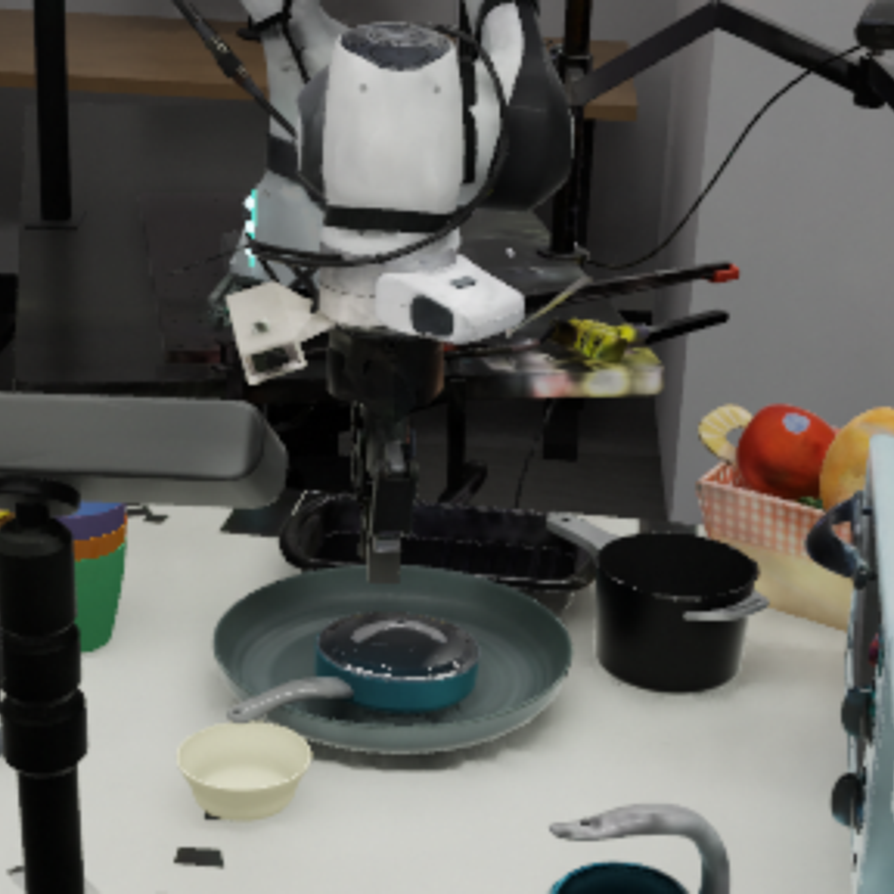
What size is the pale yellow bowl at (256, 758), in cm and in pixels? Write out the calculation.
Physical size ≈ 7.8 cm
Opposite edges: (180, 772), (307, 772)
Size in the image = 307 - 180 = 127 px
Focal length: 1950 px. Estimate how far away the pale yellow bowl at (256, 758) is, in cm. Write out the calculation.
Depth = focal length · physical size / size in the image = 1950 · 7.8 / 127 = 119.8 cm
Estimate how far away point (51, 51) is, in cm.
216.5
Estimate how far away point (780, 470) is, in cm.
150.4
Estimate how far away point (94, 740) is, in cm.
128.4
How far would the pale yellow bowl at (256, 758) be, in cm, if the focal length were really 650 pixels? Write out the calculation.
Depth = focal length · physical size / size in the image = 650 · 7.8 / 127 = 39.9 cm
